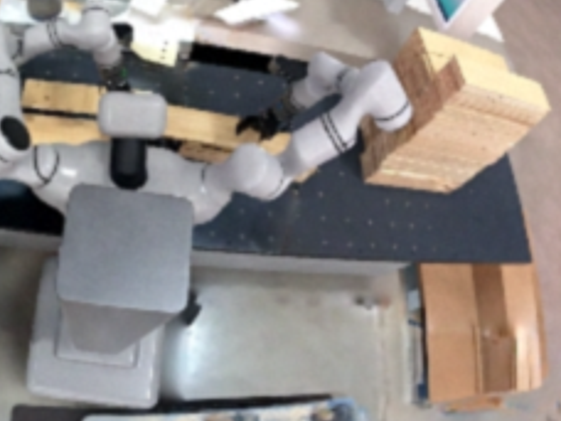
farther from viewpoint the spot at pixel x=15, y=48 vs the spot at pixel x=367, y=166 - the spot at pixel x=367, y=166
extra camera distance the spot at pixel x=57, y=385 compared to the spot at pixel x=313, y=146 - 67 centimetres
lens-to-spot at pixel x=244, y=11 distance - 137 centimetres
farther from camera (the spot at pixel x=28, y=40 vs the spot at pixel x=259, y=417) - the spot at pixel x=259, y=417
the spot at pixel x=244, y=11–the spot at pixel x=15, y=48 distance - 81 centimetres
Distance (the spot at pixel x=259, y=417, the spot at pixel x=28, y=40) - 167 centimetres
